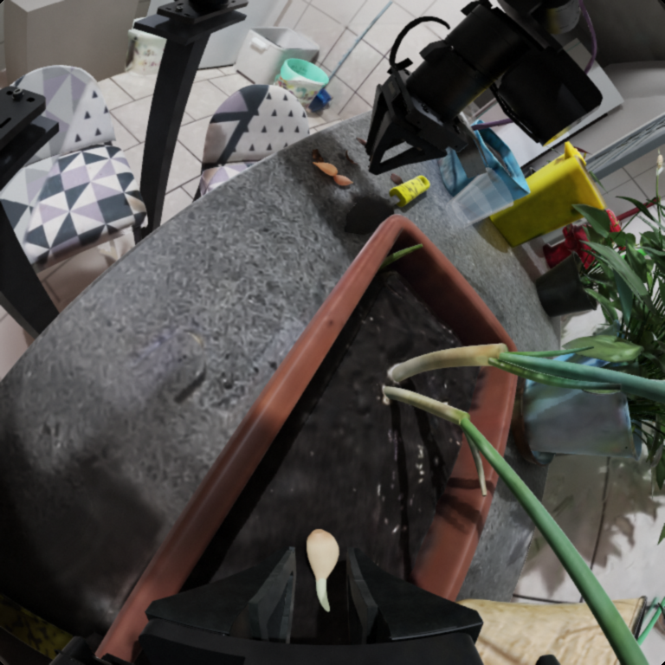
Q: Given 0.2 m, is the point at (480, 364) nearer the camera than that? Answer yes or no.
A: yes
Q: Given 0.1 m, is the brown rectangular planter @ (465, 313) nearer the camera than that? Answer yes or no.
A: no
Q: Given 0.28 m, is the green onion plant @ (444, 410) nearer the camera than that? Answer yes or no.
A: yes
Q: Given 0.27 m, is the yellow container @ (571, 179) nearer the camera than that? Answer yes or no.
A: no
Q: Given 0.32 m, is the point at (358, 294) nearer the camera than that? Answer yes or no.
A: yes
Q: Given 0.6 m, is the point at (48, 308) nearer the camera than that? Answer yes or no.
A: yes
